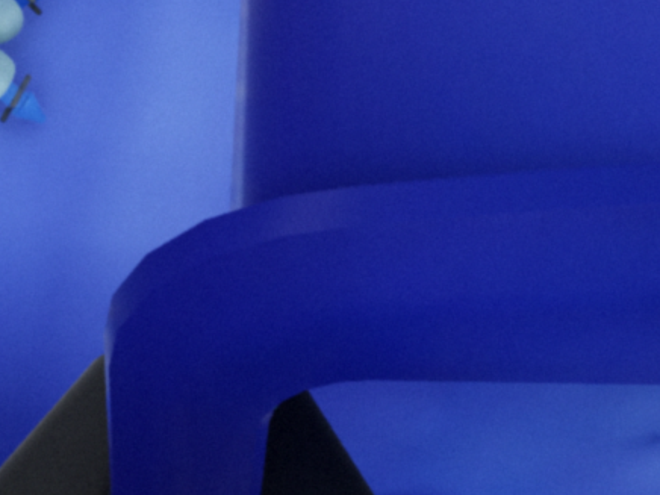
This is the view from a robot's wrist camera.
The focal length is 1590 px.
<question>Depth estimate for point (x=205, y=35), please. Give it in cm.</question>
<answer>38.5</answer>
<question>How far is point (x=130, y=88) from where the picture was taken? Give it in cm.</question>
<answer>38.0</answer>
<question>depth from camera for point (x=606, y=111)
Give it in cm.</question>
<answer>7.8</answer>
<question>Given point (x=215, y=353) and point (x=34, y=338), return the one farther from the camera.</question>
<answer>point (x=34, y=338)</answer>
